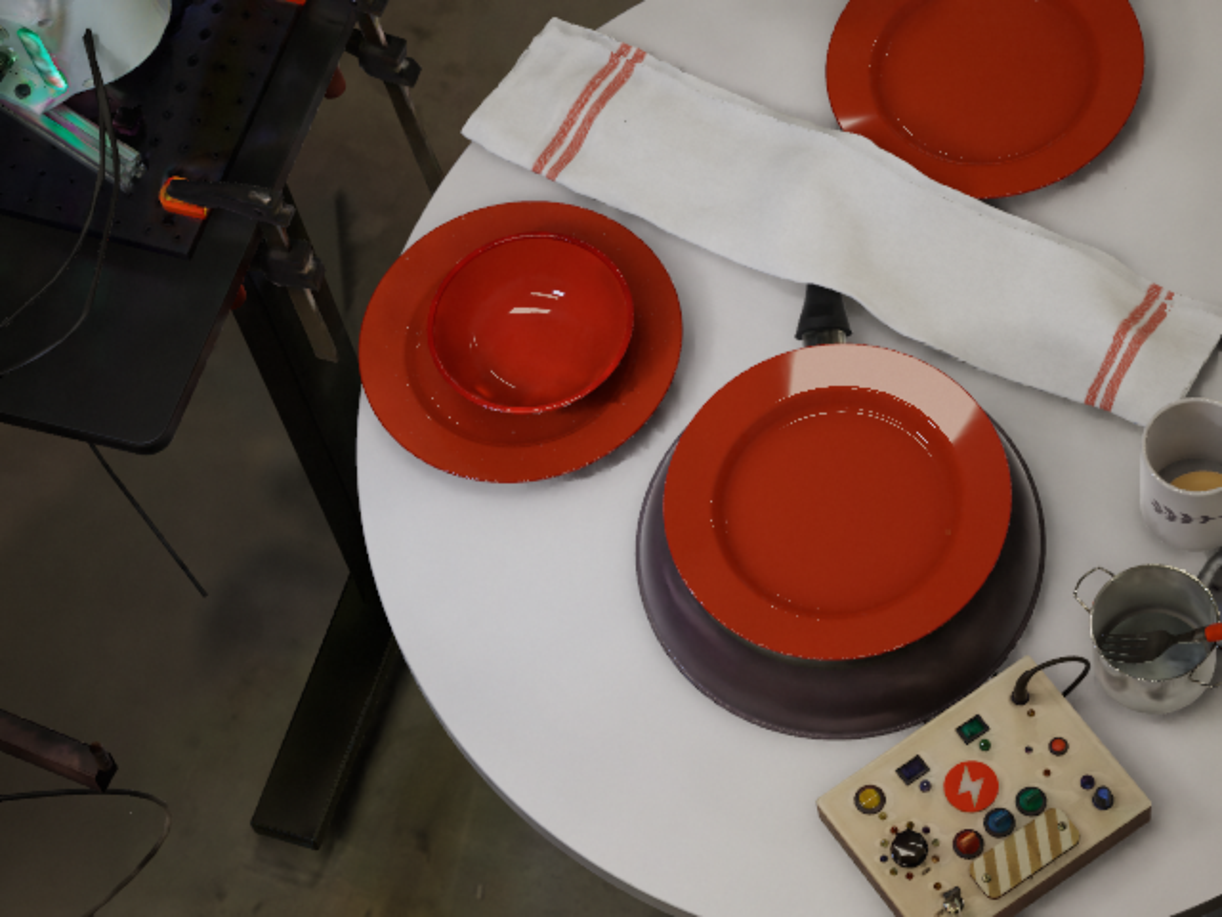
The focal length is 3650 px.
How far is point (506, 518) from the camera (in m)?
2.84
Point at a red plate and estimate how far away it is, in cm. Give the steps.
Location: (877, 507)
Endpoints: (663, 502), (1011, 502)
Apparent span = 1011 - 663 = 348 px
Physical span ≈ 25.8 cm
Depth = focal length × physical span / apparent span = 3650 × 25.8 / 348 = 270.6 cm
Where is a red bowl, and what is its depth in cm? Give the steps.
Location: (535, 321)
Endpoints: (437, 369), (624, 276)
Apparent span = √((624 - 437)² + (369 - 276)²) = 209 px
Physical span ≈ 16.3 cm
Depth = focal length × physical span / apparent span = 3650 × 16.3 / 209 = 284.7 cm
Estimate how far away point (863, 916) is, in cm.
265.4
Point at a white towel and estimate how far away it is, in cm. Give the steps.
Location: (665, 138)
Endpoints: (509, 72), (1197, 375)
Apparent span = √((1197 - 509)² + (375 - 72)²) = 752 px
Physical span ≈ 62.9 cm
Depth = focal length × physical span / apparent span = 3650 × 62.9 / 752 = 305.3 cm
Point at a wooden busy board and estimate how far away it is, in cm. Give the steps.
Location: (1012, 770)
Endpoints: (872, 886), (1095, 733)
Apparent span = √((1095 - 872)² + (886 - 733)²) = 270 px
Physical span ≈ 19.9 cm
Depth = focal length × physical span / apparent span = 3650 × 19.9 / 270 = 269.0 cm
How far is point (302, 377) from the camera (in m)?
3.17
